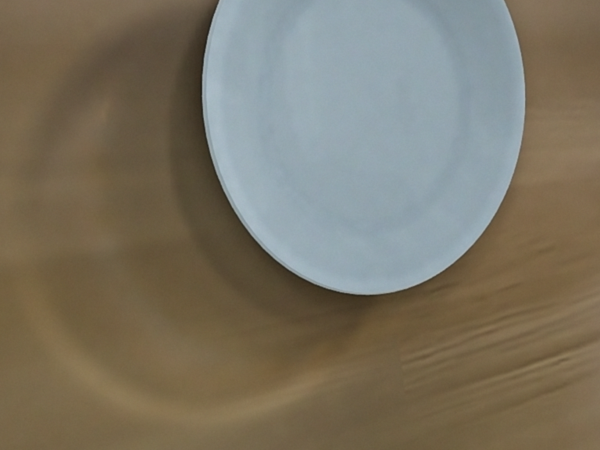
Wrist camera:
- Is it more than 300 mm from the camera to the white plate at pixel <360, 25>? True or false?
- False.
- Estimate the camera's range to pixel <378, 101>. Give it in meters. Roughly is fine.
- Approximately 0.26 m.
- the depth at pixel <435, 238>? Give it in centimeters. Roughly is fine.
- Approximately 28 cm.
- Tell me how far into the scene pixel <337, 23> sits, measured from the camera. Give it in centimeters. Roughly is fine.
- Approximately 25 cm.
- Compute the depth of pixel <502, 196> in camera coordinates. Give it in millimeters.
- Approximately 286 mm.
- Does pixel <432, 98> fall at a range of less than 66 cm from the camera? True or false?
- True.
